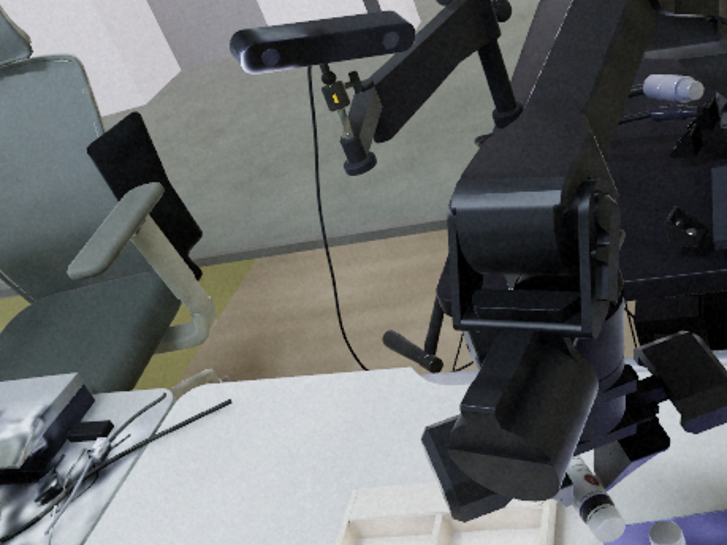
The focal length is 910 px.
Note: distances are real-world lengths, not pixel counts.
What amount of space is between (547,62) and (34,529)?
0.782m

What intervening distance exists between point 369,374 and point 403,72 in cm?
34.9

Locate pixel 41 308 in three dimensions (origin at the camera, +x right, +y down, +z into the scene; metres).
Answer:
(-0.779, 0.086, 2.181)

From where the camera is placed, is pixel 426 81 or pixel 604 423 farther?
pixel 426 81

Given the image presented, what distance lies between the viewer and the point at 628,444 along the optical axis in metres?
0.558

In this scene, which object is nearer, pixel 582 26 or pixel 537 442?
pixel 537 442

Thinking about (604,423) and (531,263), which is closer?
(531,263)

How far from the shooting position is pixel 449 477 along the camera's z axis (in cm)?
53.0

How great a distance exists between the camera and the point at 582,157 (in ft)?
1.397

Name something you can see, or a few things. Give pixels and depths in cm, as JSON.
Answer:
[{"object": "flat rectangular box", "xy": [3, 412], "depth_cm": 111.4}]

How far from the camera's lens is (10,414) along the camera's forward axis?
1104 millimetres

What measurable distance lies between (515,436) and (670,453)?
1.315 ft

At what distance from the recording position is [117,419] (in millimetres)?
1114

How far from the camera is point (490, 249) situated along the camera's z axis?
43.9 cm

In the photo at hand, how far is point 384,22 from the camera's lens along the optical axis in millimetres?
848

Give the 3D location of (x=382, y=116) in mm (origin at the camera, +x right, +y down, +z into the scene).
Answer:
(21, -174, 1012)

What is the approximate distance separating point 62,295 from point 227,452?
4.467 ft

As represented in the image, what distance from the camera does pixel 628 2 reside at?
50.2 cm
